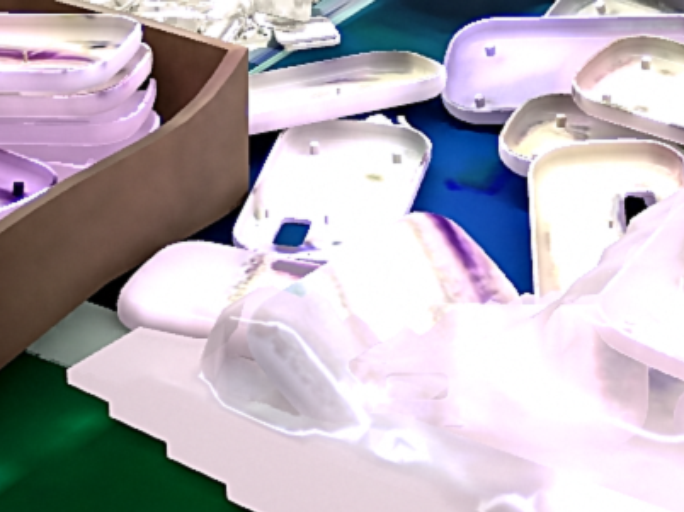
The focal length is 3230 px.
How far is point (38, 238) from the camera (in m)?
0.86
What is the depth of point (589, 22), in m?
1.05
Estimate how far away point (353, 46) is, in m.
1.07
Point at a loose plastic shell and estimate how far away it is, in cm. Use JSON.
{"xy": [426, 77], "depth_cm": 103.7}
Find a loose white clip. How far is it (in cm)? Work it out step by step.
Pixel: (327, 29)
Edges: (275, 36), (336, 30)
Span in the image = sqrt((336 - 275)**2 + (36 - 30)**2) = 61 px
True span ~ 2.0 cm
Depth = focal length * true span / span in the image = 3230 * 2.0 / 61 = 105.9 cm
